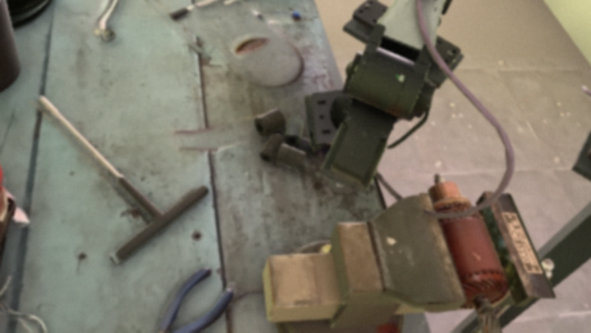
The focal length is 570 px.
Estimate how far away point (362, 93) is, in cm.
56.8
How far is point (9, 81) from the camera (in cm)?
85.9
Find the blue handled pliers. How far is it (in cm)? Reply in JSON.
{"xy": [172, 308], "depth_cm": 66.9}
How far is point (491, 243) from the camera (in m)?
0.629
